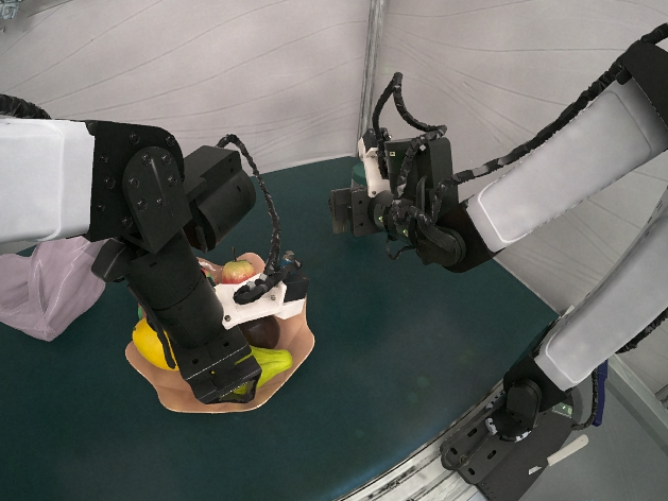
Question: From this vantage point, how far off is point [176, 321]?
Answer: 20.6 cm

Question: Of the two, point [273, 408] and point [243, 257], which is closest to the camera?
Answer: Point [273, 408]

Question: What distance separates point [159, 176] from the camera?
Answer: 13.9 cm

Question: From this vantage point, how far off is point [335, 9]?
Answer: 59.9 cm

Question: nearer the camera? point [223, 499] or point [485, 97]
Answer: Point [223, 499]

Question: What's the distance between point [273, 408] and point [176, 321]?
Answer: 20.2 cm

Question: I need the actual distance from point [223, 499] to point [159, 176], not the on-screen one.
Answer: 33.6 cm

